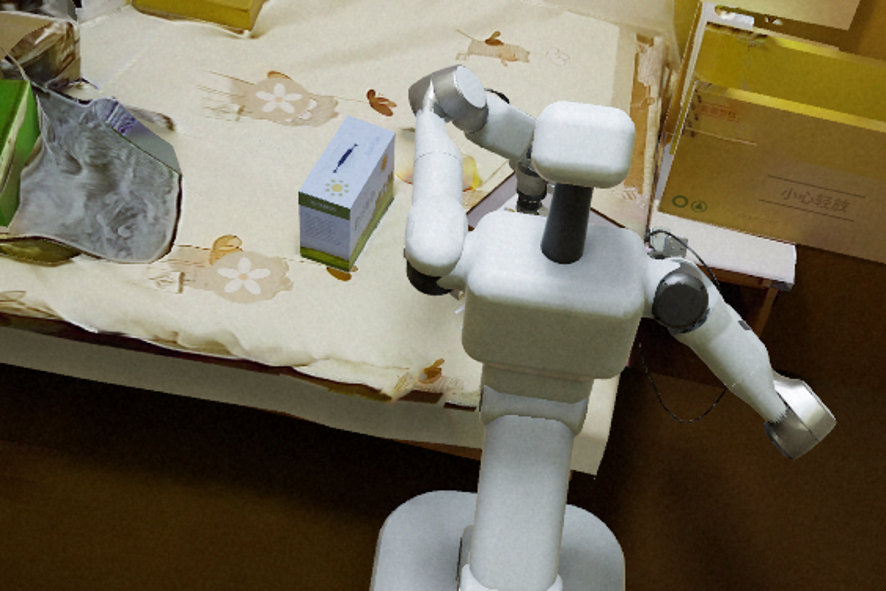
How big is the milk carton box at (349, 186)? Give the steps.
Physical size: about 34.5 cm
Edge pixels: (308, 259), (383, 128)
Size in the image = sqrt((383 - 308)^2 + (259 - 128)^2) = 151 px
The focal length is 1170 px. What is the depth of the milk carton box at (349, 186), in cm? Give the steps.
Distance from the camera = focal length * physical size / size in the image = 1170 * 34.5 / 151 = 267.3 cm
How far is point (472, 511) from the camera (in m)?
2.698
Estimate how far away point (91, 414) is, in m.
3.040
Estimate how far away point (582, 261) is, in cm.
193.2
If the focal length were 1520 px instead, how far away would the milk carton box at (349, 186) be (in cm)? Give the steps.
Distance from the camera = focal length * physical size / size in the image = 1520 * 34.5 / 151 = 347.3 cm
